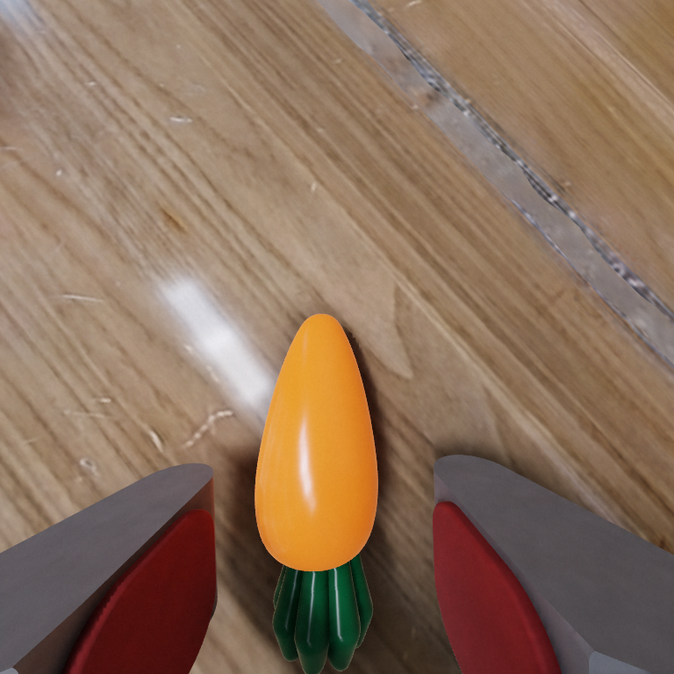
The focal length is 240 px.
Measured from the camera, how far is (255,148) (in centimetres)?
11.0

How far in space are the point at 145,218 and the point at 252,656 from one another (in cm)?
16.9

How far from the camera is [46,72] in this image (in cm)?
10.9

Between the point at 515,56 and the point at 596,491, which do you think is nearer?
the point at 596,491

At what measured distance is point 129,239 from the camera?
0.331ft

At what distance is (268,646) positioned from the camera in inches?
3.35

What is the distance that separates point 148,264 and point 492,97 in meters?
0.18

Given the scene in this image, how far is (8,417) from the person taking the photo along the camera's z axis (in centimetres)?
9.0

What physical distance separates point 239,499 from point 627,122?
0.25 meters

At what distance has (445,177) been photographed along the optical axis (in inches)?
4.47

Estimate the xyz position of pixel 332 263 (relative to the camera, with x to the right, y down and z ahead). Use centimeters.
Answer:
(-0.2, -3.1, 10.5)

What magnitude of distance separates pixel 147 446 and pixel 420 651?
0.12m

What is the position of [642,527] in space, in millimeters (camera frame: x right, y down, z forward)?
(123, 76, 98)

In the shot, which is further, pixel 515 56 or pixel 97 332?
pixel 515 56

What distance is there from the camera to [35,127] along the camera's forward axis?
105 millimetres

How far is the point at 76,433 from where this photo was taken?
0.09 meters

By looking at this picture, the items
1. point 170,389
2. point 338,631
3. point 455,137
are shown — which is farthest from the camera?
point 455,137
